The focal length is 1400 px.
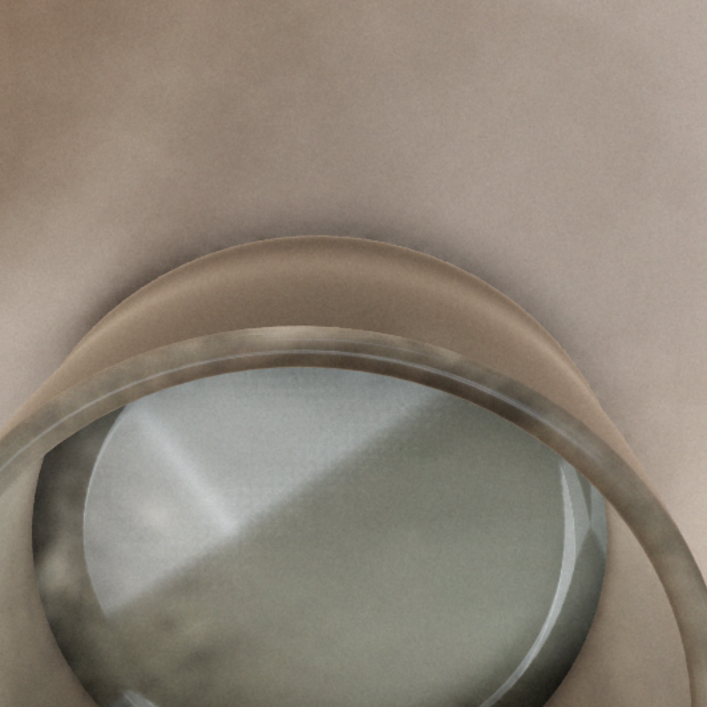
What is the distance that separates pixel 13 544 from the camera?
0.393 feet

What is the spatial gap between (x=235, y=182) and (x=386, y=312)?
0.039 m

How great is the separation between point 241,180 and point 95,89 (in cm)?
1.5

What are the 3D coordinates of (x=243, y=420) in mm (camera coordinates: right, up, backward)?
(-10, -6, -126)

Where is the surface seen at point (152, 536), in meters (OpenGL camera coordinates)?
(-0.019, -0.017, -0.128)

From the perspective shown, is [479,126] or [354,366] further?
[479,126]

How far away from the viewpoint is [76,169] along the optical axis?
0.128 metres

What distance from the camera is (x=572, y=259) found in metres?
0.130

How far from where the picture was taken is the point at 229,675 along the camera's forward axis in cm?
13.2

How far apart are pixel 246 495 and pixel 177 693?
0.021 m

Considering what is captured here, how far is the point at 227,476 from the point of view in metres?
0.127

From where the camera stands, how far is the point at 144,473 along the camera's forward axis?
0.416ft

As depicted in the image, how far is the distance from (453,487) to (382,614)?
1.4 centimetres

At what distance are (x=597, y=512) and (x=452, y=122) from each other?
38 mm

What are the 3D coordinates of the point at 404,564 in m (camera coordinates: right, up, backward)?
(0.005, -0.020, -0.129)

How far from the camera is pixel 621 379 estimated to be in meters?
0.132

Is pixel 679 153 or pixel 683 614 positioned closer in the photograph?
pixel 683 614

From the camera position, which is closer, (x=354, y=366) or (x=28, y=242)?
(x=354, y=366)

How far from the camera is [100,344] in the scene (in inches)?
3.90

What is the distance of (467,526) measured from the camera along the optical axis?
0.128 m
